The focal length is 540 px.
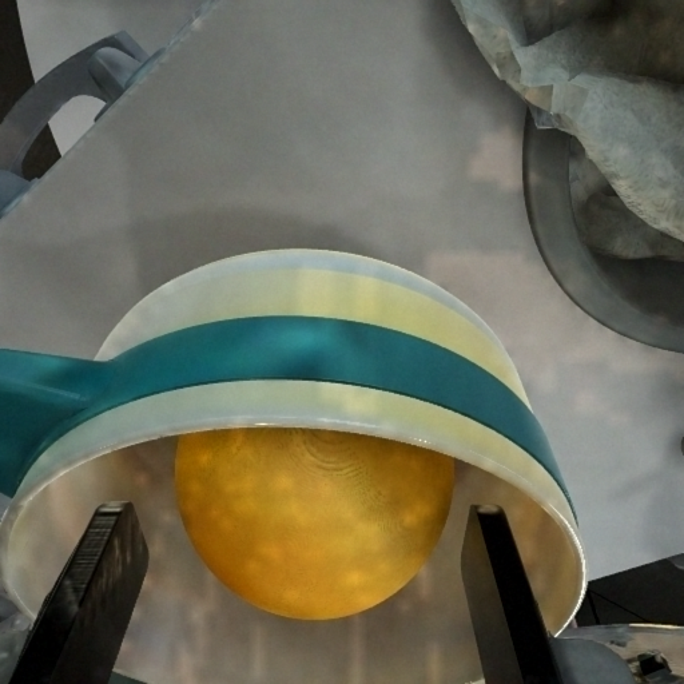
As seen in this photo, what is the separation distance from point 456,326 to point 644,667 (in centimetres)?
176.4

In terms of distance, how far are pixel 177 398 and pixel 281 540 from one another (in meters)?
0.034

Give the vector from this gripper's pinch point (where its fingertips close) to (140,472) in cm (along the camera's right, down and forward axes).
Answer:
(-5.4, 0.4, 4.5)

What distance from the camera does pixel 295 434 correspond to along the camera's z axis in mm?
101

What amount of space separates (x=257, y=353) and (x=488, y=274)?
0.097 metres

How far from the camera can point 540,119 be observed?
0.405 feet

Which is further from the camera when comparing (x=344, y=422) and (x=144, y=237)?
(x=144, y=237)

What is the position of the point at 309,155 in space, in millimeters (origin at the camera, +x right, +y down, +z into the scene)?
(-9, -49, 141)

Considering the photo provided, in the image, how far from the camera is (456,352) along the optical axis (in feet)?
0.343

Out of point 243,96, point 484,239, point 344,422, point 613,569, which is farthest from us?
point 613,569

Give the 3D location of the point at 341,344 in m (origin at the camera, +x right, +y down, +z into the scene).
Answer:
(0.000, 0.000, 0.092)

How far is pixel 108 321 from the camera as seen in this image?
0.579 feet

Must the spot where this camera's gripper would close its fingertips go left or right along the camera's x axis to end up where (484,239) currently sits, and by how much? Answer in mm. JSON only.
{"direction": "right", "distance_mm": 50}

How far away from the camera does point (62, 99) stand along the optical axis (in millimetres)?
240

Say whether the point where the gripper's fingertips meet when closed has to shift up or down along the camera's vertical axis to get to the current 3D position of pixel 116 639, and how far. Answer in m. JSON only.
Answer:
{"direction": "down", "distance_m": 0.022}

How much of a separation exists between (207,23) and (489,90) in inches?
2.65

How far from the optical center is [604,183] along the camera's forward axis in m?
0.168

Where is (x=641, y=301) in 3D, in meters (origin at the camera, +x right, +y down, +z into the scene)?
(0.096, -0.013, 0.173)

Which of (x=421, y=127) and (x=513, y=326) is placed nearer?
(x=421, y=127)

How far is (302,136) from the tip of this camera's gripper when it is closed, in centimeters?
9.0

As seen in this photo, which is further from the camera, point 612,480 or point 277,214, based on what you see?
point 612,480

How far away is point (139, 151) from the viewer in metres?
0.141

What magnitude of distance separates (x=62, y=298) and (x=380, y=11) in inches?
4.90

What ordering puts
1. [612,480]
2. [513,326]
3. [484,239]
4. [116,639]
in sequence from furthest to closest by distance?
[612,480] > [513,326] > [484,239] > [116,639]

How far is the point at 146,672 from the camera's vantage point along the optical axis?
14.4 centimetres

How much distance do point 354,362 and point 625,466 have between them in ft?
0.597

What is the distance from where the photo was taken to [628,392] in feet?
0.639
